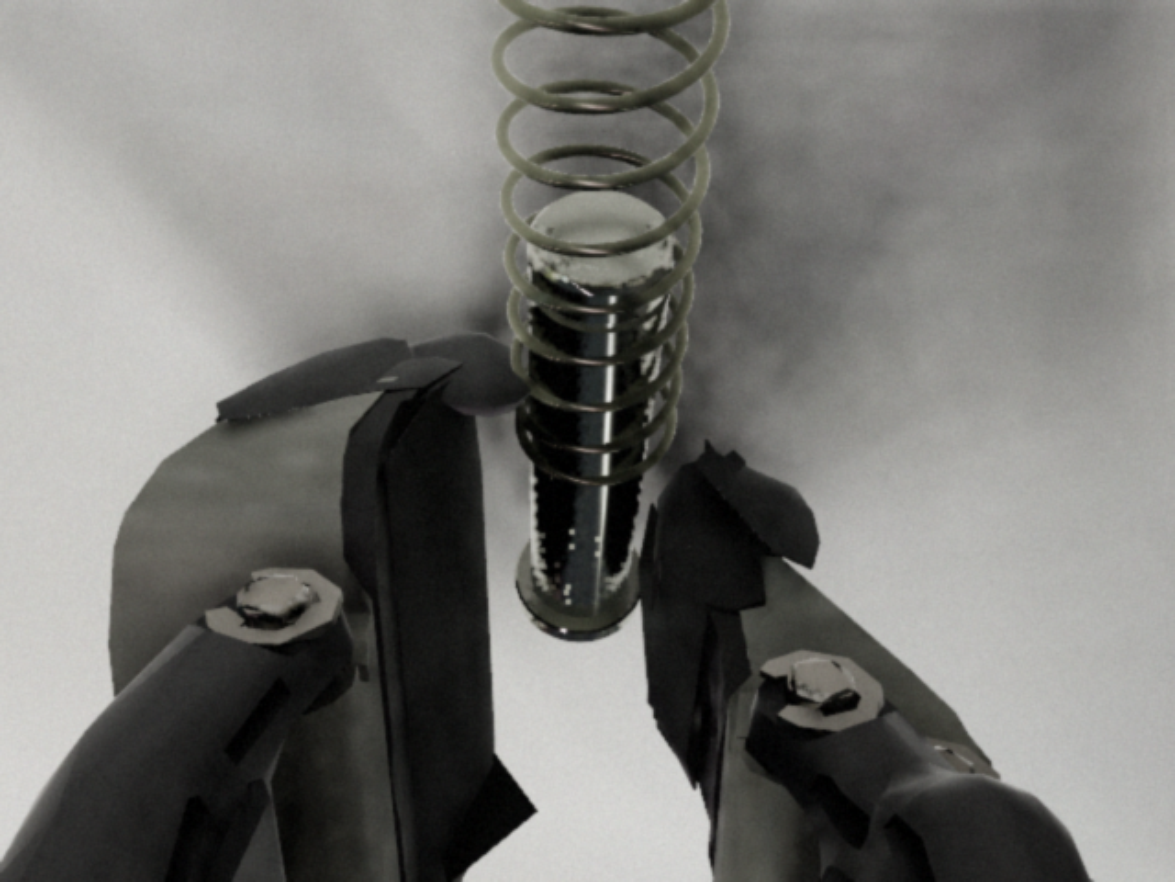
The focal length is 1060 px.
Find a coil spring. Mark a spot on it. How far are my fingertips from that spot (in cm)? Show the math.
Where the fingertips would meet: at (579, 521), depth ≈ 12.8 cm
Coil spring: at (637, 24), depth ≈ 6.2 cm
Ahead = object depth − fingertip depth = 6.2 − 12.8 = -6.6 cm
Right of the fingertips ≈ 0.4 cm
Down from the fingertips ≈ -3.4 cm
Total distance = √(ahead² + right² + down²) = √((-6.6)² + 0.4² + (-3.4)²) = 7.4 cm
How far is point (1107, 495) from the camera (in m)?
0.125
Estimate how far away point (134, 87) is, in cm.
9.2
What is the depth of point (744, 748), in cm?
7.8
